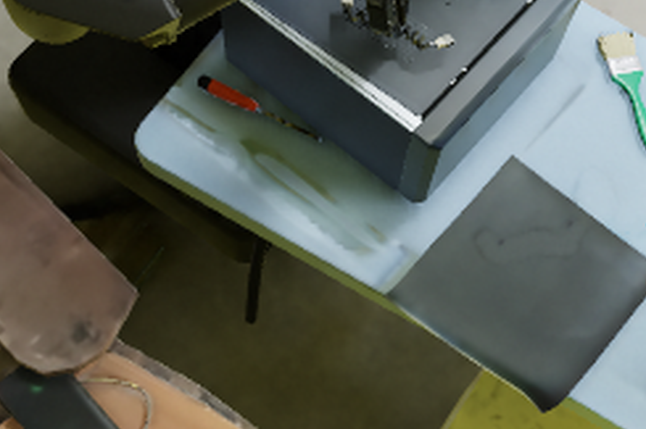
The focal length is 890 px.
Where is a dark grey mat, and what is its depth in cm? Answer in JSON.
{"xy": [573, 280], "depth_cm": 123.6}
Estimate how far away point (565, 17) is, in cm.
120.6
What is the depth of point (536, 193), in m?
1.272
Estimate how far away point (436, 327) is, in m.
1.179
